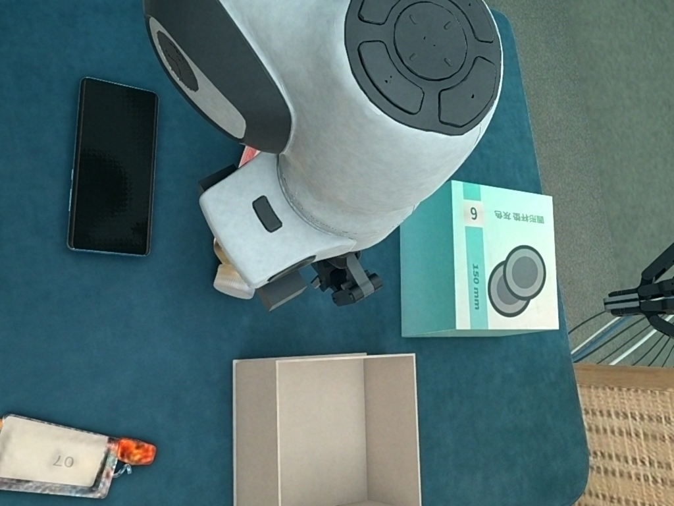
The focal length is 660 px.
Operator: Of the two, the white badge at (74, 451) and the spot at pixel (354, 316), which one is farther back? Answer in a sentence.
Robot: Of the white badge at (74, 451) and the spot at pixel (354, 316), the one farther from the camera is the spot at pixel (354, 316).
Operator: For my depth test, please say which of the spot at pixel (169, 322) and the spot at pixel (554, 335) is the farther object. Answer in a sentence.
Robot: Of the two, the spot at pixel (169, 322) and the spot at pixel (554, 335), the farther is the spot at pixel (554, 335).
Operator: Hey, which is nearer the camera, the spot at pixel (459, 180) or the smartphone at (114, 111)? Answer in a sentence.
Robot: Looking at the spot at pixel (459, 180) and the smartphone at (114, 111), what sits nearer the lens is the smartphone at (114, 111).
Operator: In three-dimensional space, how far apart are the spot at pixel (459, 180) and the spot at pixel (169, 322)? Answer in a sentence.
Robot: The estimated distance from the spot at pixel (169, 322) to the spot at pixel (459, 180) is 42.4 cm.
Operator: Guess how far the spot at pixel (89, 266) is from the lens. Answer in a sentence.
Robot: From the lens, the spot at pixel (89, 266) is about 60.1 cm away.
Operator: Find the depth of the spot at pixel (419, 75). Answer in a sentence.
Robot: The distance from the camera to the spot at pixel (419, 75) is 25.2 cm.
